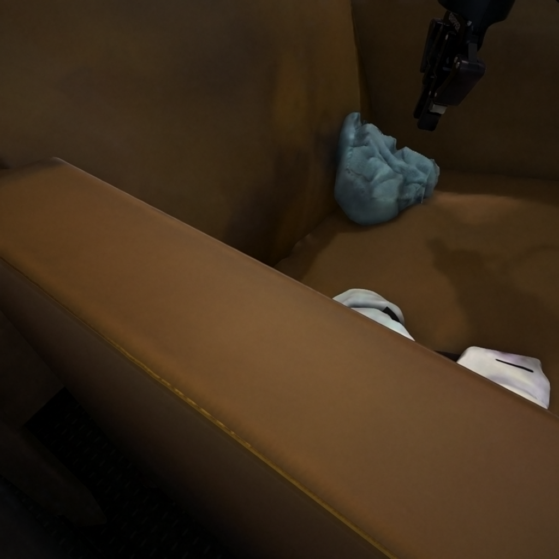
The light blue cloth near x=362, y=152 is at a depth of 65 centimetres.
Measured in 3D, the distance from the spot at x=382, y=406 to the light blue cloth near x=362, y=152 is 50 centimetres.
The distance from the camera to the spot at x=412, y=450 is 20 centimetres.
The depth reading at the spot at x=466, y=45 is 47 centimetres.
